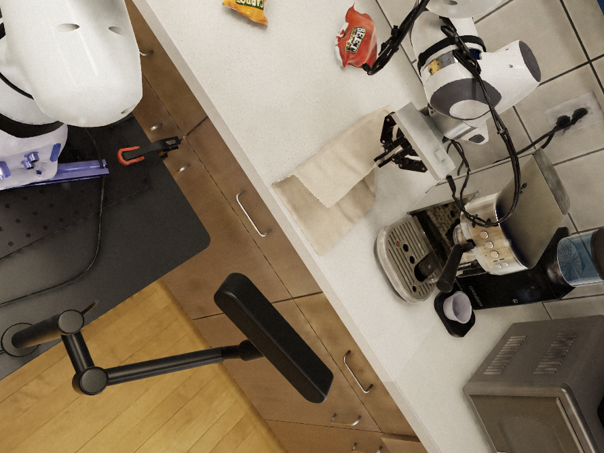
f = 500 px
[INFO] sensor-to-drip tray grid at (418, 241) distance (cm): 112.8
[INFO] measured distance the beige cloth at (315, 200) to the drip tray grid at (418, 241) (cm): 27.0
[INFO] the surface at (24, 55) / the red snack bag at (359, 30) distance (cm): 81.4
